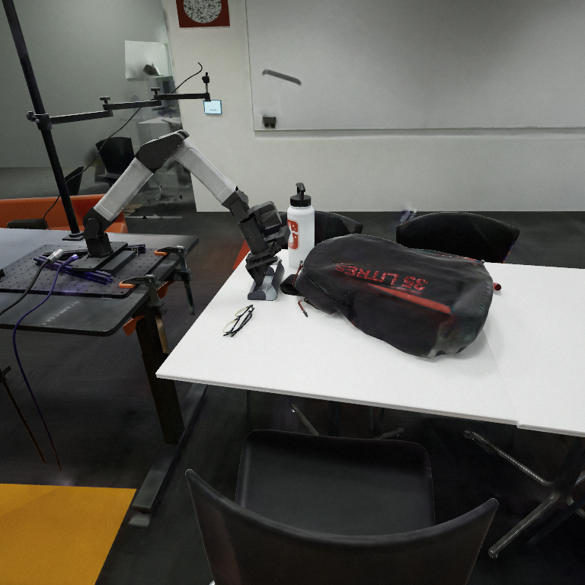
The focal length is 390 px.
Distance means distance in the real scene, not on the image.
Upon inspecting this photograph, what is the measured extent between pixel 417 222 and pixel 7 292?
1.43 metres

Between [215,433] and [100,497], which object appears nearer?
[100,497]

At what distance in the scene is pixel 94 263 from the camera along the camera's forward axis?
1110 millimetres

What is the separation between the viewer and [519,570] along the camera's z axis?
1.17m

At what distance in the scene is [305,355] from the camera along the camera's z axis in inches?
36.82

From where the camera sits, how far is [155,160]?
1005 millimetres

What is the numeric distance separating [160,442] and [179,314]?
99.5 cm

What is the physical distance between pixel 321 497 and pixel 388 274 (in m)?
0.56

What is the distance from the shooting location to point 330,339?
99.0cm

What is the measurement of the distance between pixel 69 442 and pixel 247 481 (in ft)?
3.55

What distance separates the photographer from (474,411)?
2.520ft

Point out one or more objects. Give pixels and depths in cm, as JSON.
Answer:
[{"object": "eyeglasses", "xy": [233, 324], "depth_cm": 102.3}]

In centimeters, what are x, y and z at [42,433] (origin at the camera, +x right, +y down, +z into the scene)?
(-106.9, 60.0, 166.3)

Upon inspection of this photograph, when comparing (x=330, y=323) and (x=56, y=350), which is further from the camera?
(x=56, y=350)

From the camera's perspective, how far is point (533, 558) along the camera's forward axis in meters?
1.20

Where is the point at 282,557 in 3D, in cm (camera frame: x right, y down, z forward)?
(-1.3, 37.5, 55.0)

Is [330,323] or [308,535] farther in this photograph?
[330,323]

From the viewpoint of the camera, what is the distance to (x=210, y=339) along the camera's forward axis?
39.41 inches
